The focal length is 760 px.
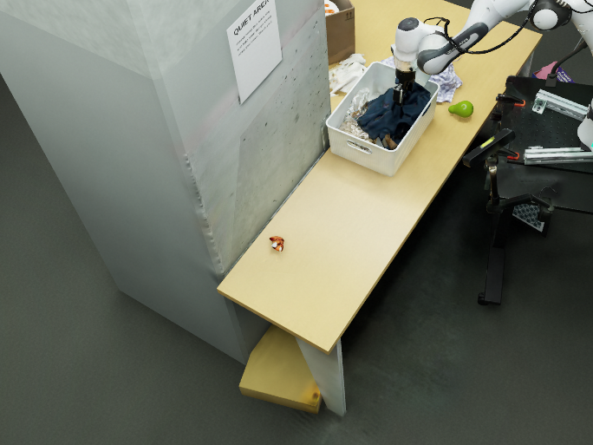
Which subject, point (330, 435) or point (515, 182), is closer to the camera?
point (515, 182)

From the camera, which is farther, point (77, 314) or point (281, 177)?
point (77, 314)

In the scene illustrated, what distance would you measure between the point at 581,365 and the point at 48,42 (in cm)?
239.0

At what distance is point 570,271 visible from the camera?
3374 millimetres

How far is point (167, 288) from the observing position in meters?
3.065

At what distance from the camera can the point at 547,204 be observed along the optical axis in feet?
8.300

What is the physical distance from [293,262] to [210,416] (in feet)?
2.927

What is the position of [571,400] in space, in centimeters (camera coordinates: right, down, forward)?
(110.4, 71.3, 304.2)

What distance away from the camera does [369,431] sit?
3.040 metres

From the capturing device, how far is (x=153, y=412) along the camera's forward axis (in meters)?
3.163

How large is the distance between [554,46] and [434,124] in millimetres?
1639

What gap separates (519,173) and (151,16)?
1.499m

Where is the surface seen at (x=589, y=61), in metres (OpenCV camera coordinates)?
(1.593, -0.875, 4.100)

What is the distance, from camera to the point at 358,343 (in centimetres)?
326.4

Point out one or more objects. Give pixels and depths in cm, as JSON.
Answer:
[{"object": "white plastic bin", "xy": [389, 159], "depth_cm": 272.0}]

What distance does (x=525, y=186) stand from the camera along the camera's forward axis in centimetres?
264.1

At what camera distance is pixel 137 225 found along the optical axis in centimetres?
271.4

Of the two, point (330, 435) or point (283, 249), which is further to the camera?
point (330, 435)
